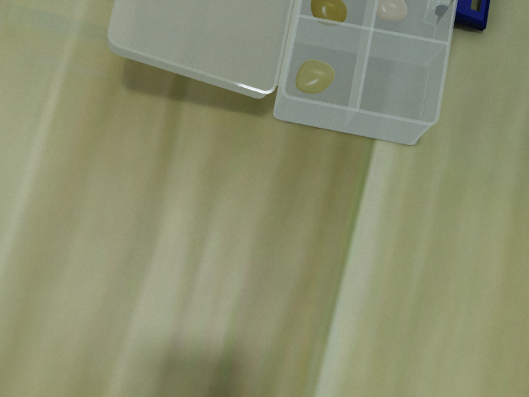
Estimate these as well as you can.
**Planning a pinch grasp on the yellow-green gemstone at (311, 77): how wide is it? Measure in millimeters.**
approx. 14 millimeters

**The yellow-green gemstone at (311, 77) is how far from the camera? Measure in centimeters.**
approx. 22.1 centimeters

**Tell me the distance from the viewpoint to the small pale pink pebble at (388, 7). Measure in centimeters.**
approx. 22.6 centimeters

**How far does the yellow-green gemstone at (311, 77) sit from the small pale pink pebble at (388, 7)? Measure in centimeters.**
approx. 4.6 centimeters

